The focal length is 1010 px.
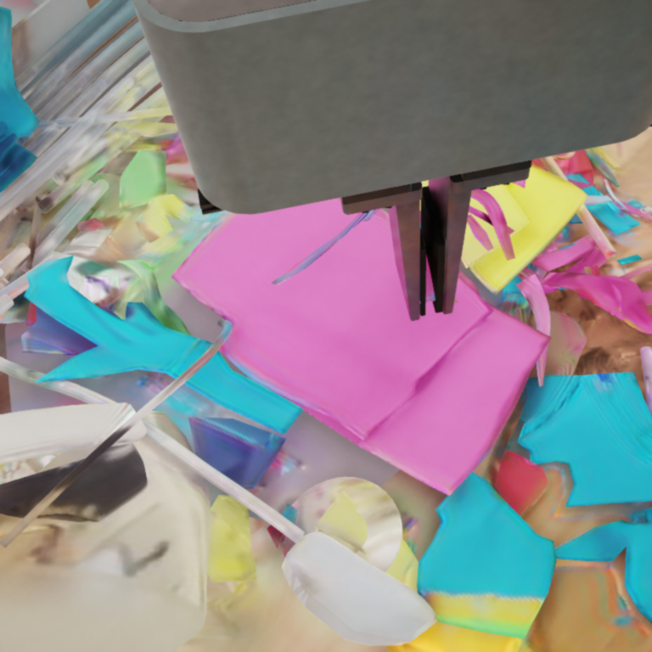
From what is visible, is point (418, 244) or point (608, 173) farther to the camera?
point (608, 173)

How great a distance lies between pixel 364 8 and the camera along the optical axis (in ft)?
0.84

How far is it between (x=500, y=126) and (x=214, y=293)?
21.4cm

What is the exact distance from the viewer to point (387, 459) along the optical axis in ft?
1.48

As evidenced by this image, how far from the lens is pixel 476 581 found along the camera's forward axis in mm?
429

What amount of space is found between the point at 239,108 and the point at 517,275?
9.83 inches

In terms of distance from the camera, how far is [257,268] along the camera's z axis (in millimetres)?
492

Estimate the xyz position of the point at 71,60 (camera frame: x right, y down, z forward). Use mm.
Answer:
(-147, -154, 583)

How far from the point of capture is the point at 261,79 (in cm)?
27.1

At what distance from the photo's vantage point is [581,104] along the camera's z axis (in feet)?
1.00

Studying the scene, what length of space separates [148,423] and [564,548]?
19.3cm

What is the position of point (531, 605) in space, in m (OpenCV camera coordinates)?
(0.087, 0.118, 0.424)

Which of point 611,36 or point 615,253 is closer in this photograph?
point 611,36

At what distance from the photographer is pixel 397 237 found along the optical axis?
376mm

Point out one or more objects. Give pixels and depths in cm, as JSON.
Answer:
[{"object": "round translucent disc", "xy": [378, 543], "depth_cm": 44.4}, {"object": "torn blue paper", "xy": [158, 349], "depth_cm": 47.3}, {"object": "pink fringed paper", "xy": [495, 218], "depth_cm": 43.6}, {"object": "blue offcut", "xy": [488, 589], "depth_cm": 42.7}]

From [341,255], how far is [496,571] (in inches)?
6.52

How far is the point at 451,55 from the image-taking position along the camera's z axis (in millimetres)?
276

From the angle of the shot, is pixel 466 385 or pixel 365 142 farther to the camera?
pixel 466 385
